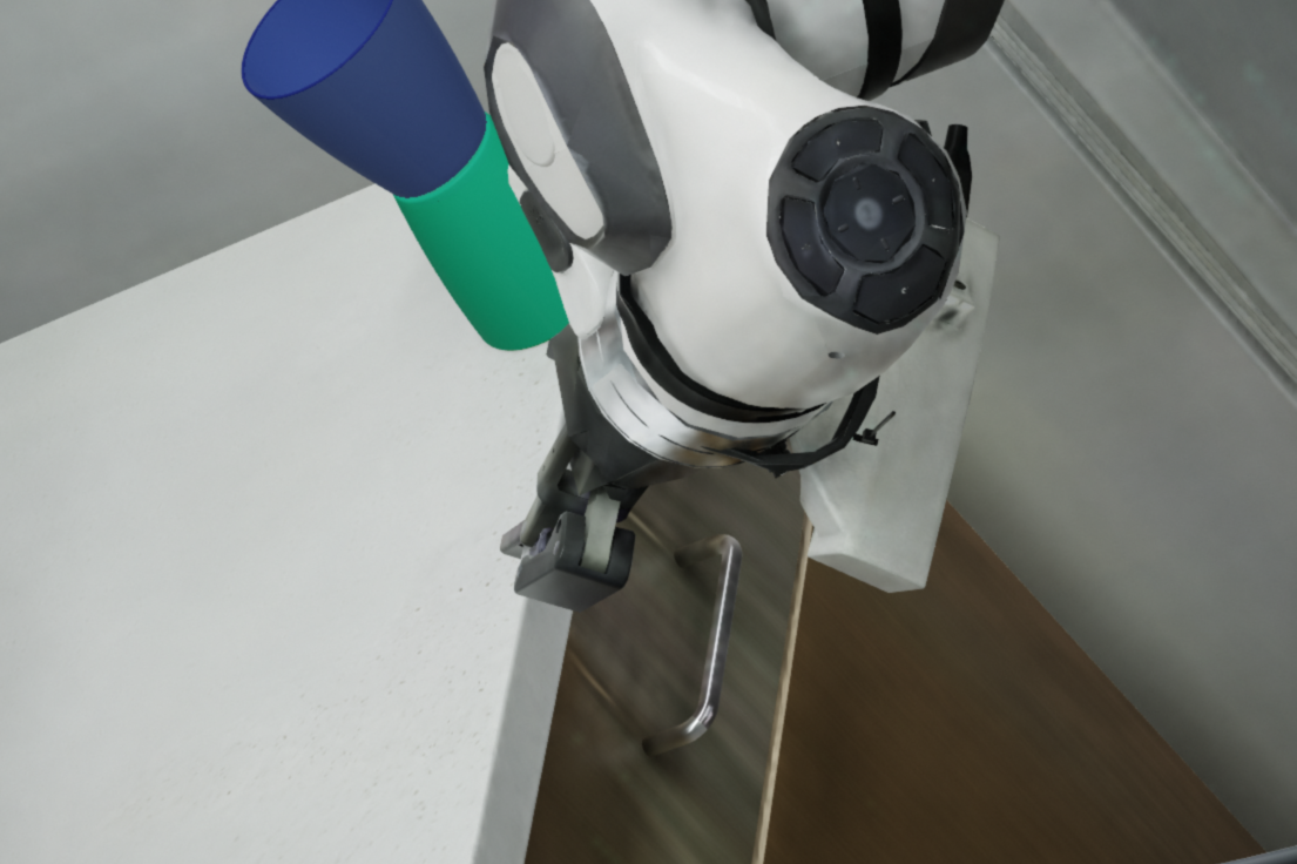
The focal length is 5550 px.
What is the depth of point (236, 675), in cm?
224.5
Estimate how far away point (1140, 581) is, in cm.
265.3
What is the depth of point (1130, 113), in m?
2.429
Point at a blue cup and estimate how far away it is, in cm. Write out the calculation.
Location: (348, 67)
Opposite edges: (312, 141), (434, 20)
Apparent span = sqrt((434 - 312)^2 + (141 - 20)^2) = 172 px
Physical span ≈ 6.8 cm
Depth = focal length * physical span / apparent span = 5550 * 6.8 / 172 = 219.4 cm
